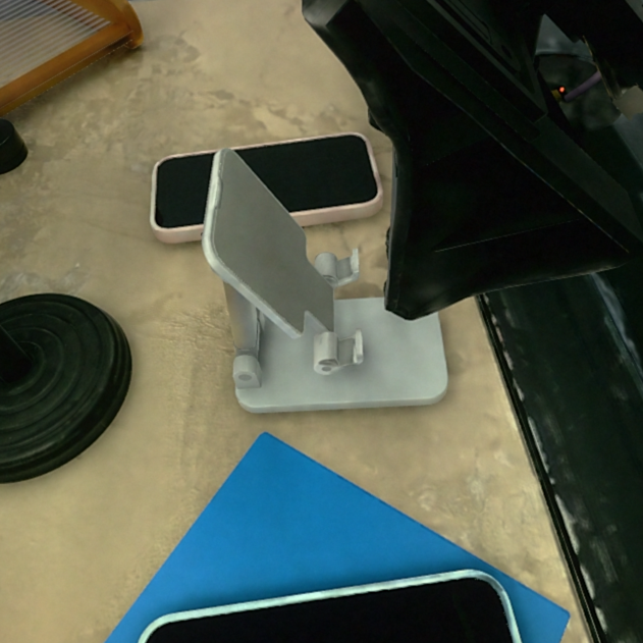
Pixel (478, 472) and the white phone stand near (272, 349) sit about 124 mm from each other.
The straight-line distance between pixel (54, 368) and pixel (405, 493) is 193 mm.
Measured in 3D, the distance from pixel (391, 337) to pixel (369, 189) is 114 mm.
The camera is separated from the white phone stand near (272, 349) by 334 mm.
Straight-line distance, pixel (73, 153) to pixel (66, 409): 234 mm.
The distance between the lens and pixel (478, 472) is 295 mm.
In camera coordinates, pixel (405, 493) has a depth of 291 mm.
Relative to the camera, pixel (391, 337) sits at a depth of 332 mm.
